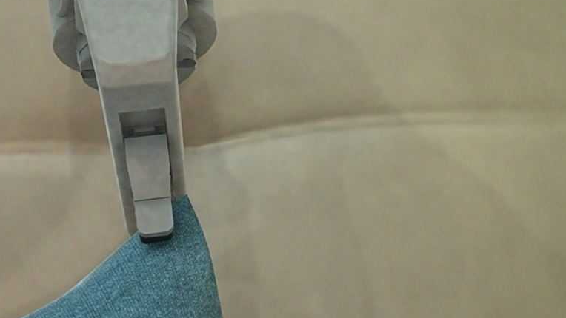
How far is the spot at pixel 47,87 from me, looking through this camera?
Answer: approximately 1.025 metres
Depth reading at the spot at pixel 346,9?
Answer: approximately 1.057 metres
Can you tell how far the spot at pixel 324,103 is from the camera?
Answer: approximately 1.030 metres
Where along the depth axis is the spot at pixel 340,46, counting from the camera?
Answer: approximately 1.046 metres
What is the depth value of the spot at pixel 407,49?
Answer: approximately 1.049 metres
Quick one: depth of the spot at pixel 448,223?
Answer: approximately 1.000 metres
